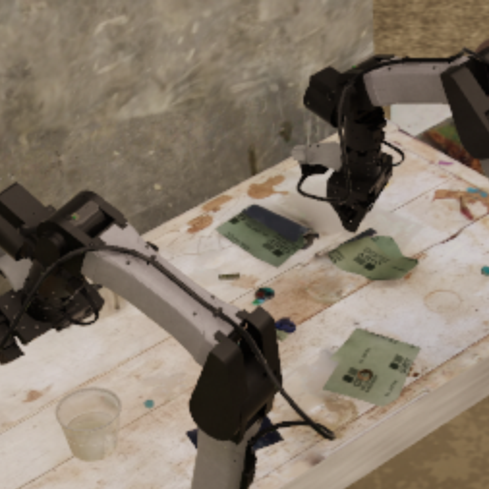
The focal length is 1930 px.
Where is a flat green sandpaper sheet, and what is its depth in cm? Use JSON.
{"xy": [364, 348], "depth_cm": 275.2}
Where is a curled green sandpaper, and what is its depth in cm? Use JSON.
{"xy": [343, 256], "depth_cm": 291.3}
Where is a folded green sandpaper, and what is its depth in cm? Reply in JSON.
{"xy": [277, 234], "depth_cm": 298.4}
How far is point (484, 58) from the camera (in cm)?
241.8
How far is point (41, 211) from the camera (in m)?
2.16
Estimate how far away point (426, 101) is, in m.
2.60
